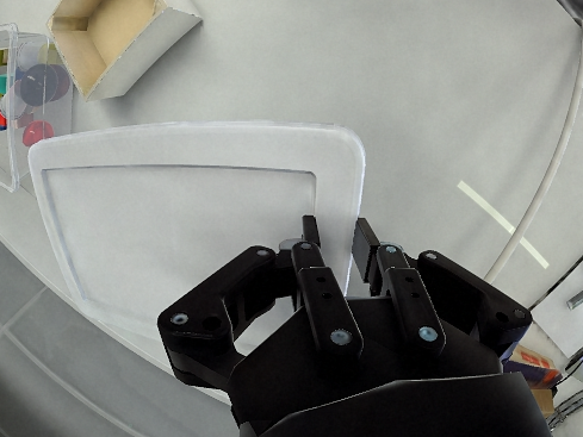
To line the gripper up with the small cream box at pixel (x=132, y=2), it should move 20 cm left and 21 cm up.
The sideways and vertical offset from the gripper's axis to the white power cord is 23 cm right and 13 cm up.
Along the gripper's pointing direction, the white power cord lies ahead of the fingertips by 3 cm.
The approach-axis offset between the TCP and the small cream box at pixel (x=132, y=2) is 15 cm.
